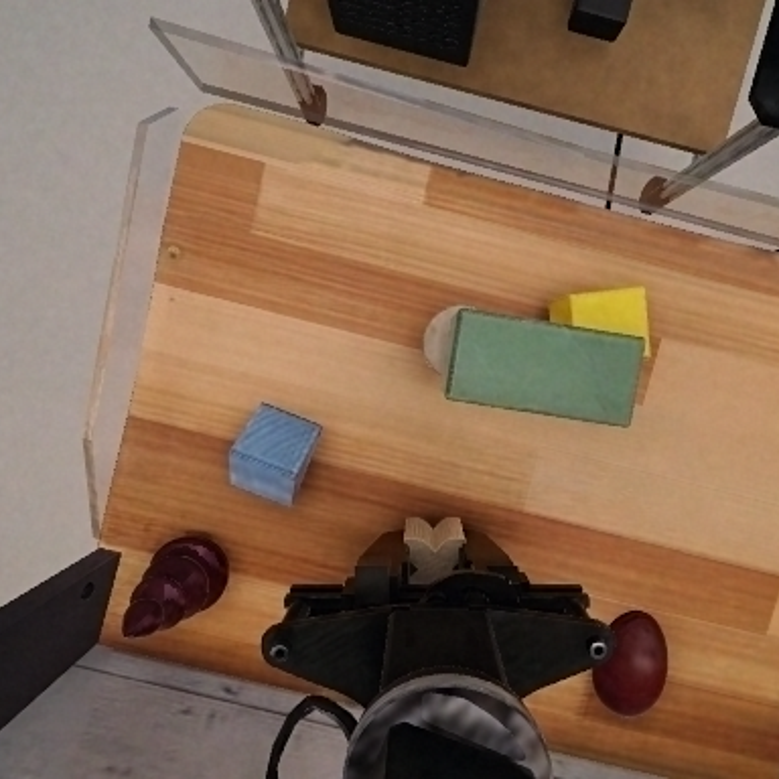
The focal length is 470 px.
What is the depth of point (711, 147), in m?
0.560
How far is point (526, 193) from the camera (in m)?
0.203
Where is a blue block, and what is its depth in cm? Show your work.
Position in the image: (274, 467)
Edge pixels: (255, 493), (287, 411)
Apparent size = sqrt((287 - 255)^2 + (493 - 411)^2) = 88 px
Physical size ≈ 3.8 cm
Distance from the camera = focal length * physical size / apparent size = 470 * 3.8 / 88 = 20.3 cm
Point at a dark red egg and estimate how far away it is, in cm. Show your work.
Position in the image: (623, 690)
Edge pixels: (614, 713), (651, 617)
Apparent size = sqrt((651 - 614)^2 + (713 - 617)^2) = 103 px
Physical size ≈ 4.6 cm
Distance from the camera = focal length * physical size / apparent size = 470 * 4.6 / 103 = 21.0 cm
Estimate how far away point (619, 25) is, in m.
0.519
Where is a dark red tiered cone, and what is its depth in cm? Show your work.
Position in the image: (203, 575)
Edge pixels: (128, 607), (224, 555)
Apparent size = sqrt((224 - 128)^2 + (607 - 555)^2) = 109 px
Physical size ≈ 4.1 cm
Distance from the camera = focal length * physical size / apparent size = 470 * 4.1 / 109 = 17.7 cm
